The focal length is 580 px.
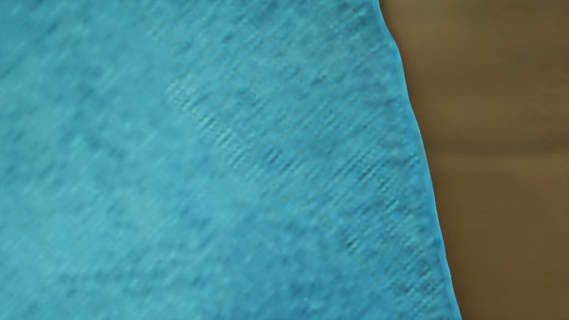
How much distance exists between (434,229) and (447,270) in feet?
0.041

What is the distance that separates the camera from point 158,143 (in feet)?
0.546

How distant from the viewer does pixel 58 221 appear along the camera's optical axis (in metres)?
0.166

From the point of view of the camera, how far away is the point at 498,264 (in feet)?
0.559

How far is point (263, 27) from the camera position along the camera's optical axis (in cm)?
16.7

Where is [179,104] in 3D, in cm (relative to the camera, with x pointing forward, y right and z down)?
(16.6, -3.0, -1.6)

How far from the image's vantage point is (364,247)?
0.167 metres

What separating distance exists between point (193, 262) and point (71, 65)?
0.219 feet

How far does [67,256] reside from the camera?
16.6cm

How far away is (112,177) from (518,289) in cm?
12.3

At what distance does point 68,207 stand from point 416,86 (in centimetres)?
10.7

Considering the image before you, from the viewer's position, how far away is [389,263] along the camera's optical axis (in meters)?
0.168

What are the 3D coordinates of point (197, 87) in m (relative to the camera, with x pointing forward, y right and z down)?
(0.167, -0.025, -0.021)

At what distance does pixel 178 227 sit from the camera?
0.546 ft

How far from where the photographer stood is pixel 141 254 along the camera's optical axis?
0.166 meters

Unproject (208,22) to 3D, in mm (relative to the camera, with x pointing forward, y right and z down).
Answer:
(167, -22, -40)

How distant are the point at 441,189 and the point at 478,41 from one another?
0.147 ft

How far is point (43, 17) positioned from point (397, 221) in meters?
0.118
